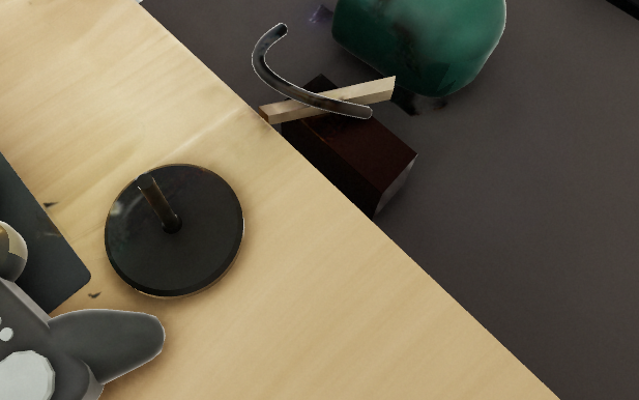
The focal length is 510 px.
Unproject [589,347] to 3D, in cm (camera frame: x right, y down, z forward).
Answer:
(17.7, 9.8, 37.2)

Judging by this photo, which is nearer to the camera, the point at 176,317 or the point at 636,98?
the point at 176,317

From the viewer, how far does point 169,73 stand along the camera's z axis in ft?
1.106

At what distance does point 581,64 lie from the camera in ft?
1.515

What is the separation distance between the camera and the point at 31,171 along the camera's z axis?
304 mm

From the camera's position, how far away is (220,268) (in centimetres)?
27.8

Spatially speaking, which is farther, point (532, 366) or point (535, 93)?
point (535, 93)

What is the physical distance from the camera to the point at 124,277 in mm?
273

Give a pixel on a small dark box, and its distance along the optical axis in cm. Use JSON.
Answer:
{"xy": [350, 149], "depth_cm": 36.0}

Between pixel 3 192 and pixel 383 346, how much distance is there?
0.796ft

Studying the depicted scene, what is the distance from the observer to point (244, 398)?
0.865ft

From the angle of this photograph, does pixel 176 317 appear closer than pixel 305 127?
Yes

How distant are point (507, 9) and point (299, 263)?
334 millimetres

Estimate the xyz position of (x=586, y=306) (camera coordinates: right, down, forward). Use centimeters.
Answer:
(18.1, 7.2, 38.3)

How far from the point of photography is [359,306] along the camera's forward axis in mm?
285

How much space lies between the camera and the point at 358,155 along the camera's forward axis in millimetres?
358

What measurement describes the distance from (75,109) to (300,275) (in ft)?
0.611

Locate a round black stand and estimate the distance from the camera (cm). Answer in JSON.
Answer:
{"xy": [146, 224], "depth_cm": 28.3}

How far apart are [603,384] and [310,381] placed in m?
0.211
